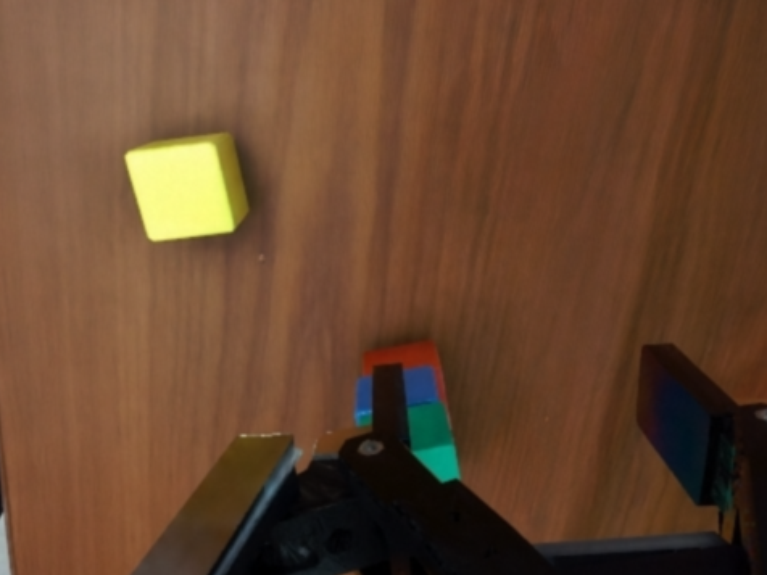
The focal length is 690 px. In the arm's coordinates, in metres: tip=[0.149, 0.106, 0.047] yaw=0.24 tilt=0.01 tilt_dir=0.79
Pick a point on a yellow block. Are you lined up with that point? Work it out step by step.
Yellow block: pixel (165, 184)
Spot straight below the gripper: (463, 269)
Gap right in the picture ≈ -0.097 m
Gap up in the picture ≈ 0.043 m
Picture right, in the arm's axes = (cos(yaw), sin(yaw)) = (cos(0.24), sin(0.24)) = (0.971, 0.238)
Picture up, in the arm's axes = (-sin(yaw), cos(yaw)) = (-0.238, 0.971)
Move = gap right * picture right + gap up * picture up = -0.097 * (0.971, 0.238) + 0.043 * (-0.238, 0.971) = (-0.104, 0.019) m
Target = tip + move = (0.149, 0.106) + (-0.104, 0.019) = (0.045, 0.125) m
Distance to move = sqrt((-0.104)^2 + 0.019^2) = 0.106 m
Lined up (within 0.02 m)? 0.106 >= 0.02, so no
